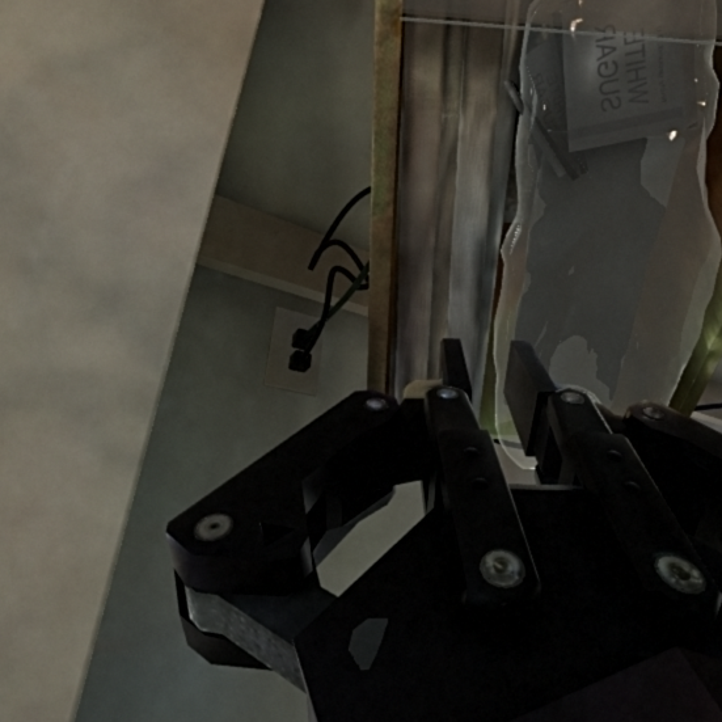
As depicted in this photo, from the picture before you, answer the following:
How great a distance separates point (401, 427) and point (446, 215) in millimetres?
125

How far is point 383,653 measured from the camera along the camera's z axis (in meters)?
0.070

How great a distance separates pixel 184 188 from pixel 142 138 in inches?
0.91

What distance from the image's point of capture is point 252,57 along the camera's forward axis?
0.498 metres

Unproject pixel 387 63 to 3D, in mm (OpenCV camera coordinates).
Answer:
(11, -99, 156)

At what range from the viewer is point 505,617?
6.7 cm

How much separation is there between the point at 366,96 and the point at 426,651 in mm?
562

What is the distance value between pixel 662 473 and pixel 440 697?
8.6 cm

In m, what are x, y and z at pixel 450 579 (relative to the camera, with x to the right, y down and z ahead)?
(0.015, 0.034, 0.078)

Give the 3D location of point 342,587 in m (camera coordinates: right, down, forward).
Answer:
(-0.011, 0.254, 0.583)

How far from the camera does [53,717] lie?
12.1cm

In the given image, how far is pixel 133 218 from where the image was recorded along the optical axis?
173mm

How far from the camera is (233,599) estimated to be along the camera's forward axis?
8.3cm

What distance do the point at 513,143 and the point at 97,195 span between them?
159mm

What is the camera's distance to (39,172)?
6.48 inches

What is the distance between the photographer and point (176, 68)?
205 mm

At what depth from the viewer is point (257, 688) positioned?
0.513m
